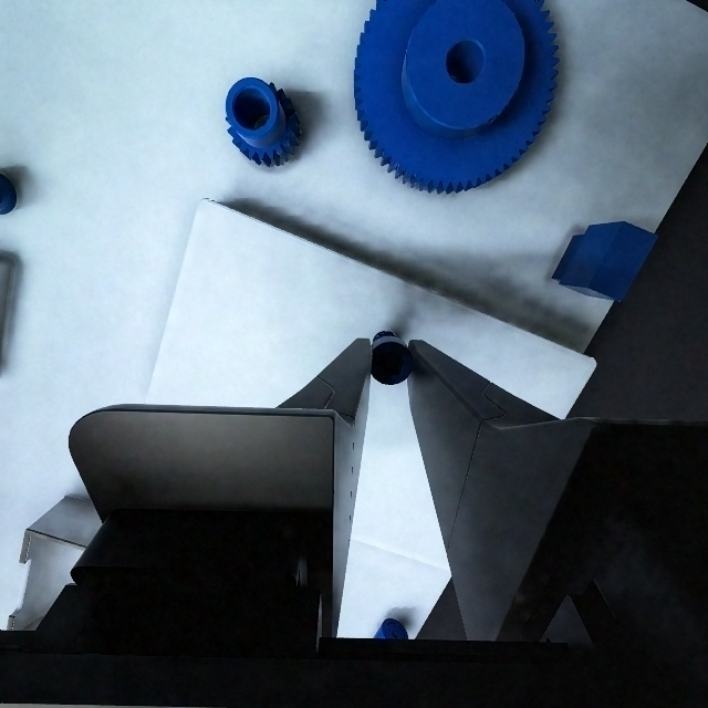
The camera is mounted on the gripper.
From the viewpoint of this shot, is the blue rectangular block at 610,261 under 0.07 metres away? (Y/N)

N

does the small blue gear at 249,105 exceed 0.2 metres in distance from the camera
(Y/N)

N

What's the camera's distance to the small blue bolt at 394,350 in meters?

0.101

Pixel 582,481: less than 0.03 metres from camera? (Y/N)

N

I'm wondering how far the blue rectangular block at 610,261 is from the small blue bolt at 394,350. Measure in meters.

0.072

Using depth, how far is pixel 93,226 from pixel 584,106 in meters?

0.177

